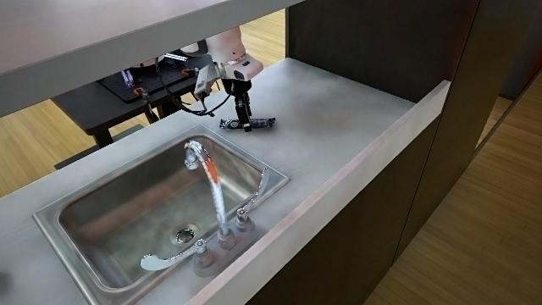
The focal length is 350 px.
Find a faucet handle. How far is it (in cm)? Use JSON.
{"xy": [147, 261], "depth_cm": 56.6}
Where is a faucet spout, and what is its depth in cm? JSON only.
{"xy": [215, 189], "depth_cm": 57.3}
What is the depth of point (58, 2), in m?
0.303
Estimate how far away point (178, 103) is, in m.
0.758
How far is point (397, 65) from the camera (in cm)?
107.4
